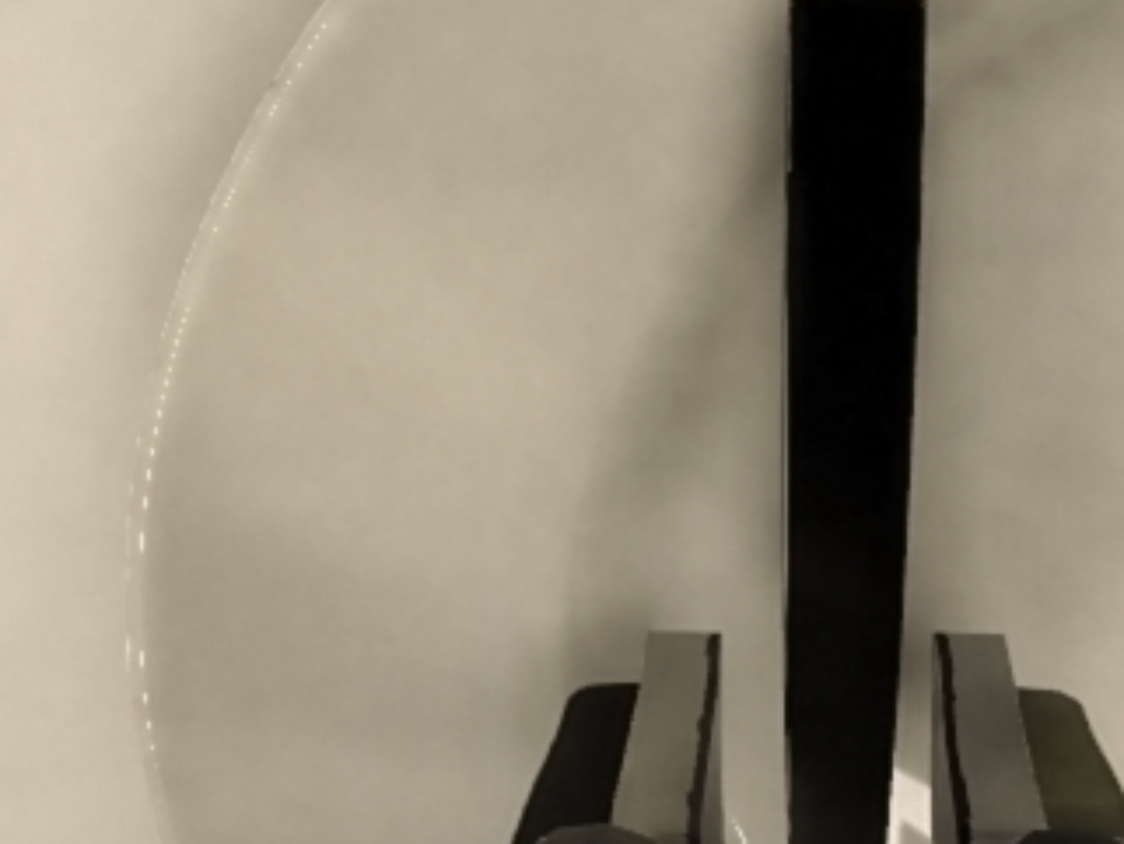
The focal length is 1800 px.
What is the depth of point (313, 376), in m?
0.158
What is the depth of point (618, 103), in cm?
15.0
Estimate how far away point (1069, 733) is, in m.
0.162
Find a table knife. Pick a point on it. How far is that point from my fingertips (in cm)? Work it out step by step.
Where the fingertips would meet: at (830, 721), depth: about 17.7 cm
Table knife: at (859, 64), depth: about 14.6 cm
Ahead = object depth - fingertip depth = 14.6 - 17.7 = -3.1 cm
Right of the fingertips: about 0.2 cm
Down from the fingertips: about -6.2 cm
Straight-line distance = sqrt(ahead^2 + right^2 + down^2) = sqrt((-3.1)^2 + 0.2^2 + (-6.2)^2) = 6.9 cm
